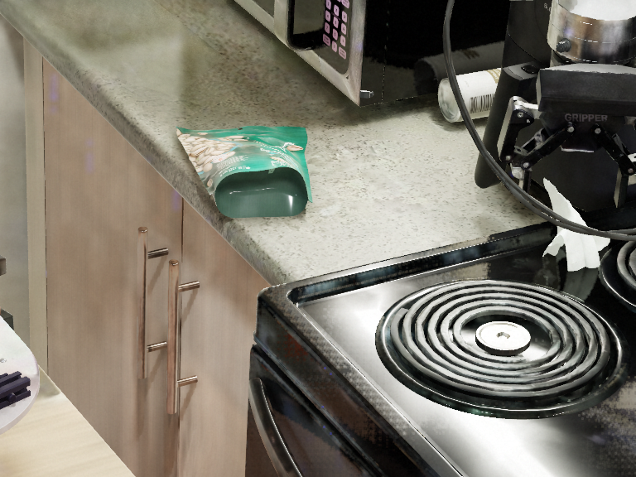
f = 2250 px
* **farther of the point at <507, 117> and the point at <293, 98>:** the point at <293, 98>
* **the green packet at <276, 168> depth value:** 234 centimeters
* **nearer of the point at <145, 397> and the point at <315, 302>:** the point at <315, 302>
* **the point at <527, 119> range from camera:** 214 centimeters
